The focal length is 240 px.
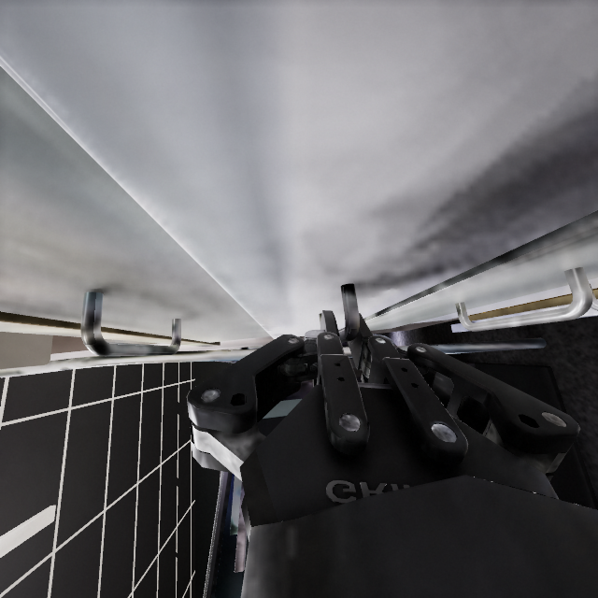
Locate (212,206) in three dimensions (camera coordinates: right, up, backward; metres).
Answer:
(-0.020, 0.022, -0.055)

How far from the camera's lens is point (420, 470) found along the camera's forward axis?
62 mm

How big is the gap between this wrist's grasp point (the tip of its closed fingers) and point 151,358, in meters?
0.553

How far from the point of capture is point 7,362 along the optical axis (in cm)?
46.5

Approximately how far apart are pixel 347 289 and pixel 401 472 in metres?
0.090

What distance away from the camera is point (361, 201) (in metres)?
0.060

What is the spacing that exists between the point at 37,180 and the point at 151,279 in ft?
0.237

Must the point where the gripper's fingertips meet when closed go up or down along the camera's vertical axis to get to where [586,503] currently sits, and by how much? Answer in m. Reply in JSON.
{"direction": "down", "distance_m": 0.449}

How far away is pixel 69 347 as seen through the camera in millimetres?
648

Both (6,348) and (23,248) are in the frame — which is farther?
(6,348)

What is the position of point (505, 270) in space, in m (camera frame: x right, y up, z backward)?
(0.115, 0.016, -0.133)

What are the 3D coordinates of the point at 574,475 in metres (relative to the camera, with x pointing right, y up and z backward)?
(0.650, -0.416, -0.563)

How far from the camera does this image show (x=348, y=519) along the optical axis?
1.39 inches

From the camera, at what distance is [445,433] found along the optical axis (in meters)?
0.067

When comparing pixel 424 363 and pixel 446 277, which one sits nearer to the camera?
pixel 424 363

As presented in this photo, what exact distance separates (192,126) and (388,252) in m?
0.080

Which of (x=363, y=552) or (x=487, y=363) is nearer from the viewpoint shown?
(x=363, y=552)

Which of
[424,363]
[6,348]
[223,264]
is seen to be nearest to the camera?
[223,264]

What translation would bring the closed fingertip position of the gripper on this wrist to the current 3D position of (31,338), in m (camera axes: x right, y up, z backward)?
(-0.605, -0.068, -0.346)

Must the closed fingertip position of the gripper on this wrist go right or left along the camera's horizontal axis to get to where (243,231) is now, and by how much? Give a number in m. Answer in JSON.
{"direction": "left", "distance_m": 0.044}

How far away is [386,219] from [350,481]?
70 mm

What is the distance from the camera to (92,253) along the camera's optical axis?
0.295ft

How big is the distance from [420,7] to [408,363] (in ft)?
0.316

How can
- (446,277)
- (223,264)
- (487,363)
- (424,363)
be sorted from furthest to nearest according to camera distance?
(487,363)
(446,277)
(424,363)
(223,264)

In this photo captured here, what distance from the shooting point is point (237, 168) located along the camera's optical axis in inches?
1.78

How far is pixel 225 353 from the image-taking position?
56.8 cm

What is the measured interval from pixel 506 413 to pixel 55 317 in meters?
0.268
